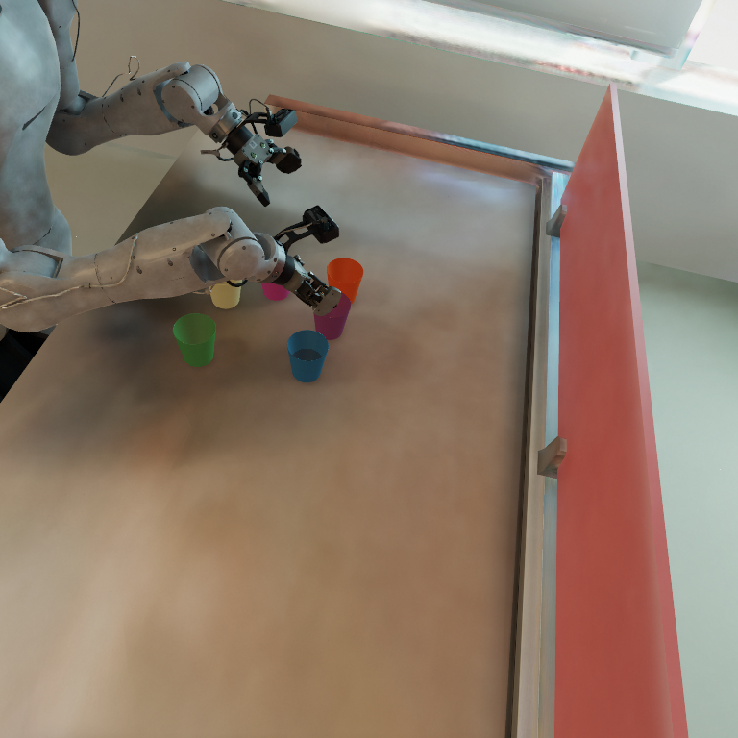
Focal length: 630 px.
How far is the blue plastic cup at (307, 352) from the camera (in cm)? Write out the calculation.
Physical size ~ 10.2 cm
Edges: (307, 329), (307, 382)
Size in pixels = 382 - 329 = 53 px
Distance from the camera = focal length * physical size / size in pixels = 630 * 10.2 / 53 = 121.2 cm
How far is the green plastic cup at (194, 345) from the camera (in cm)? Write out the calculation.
Physical size ~ 10.4 cm
Edges: (194, 313), (194, 366)
Size in pixels = 366 - 313 = 53 px
Distance from the camera = focal length * physical size / size in pixels = 630 * 10.4 / 53 = 123.6 cm
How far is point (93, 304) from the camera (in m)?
0.97
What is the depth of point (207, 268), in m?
1.01
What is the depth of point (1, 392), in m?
1.61
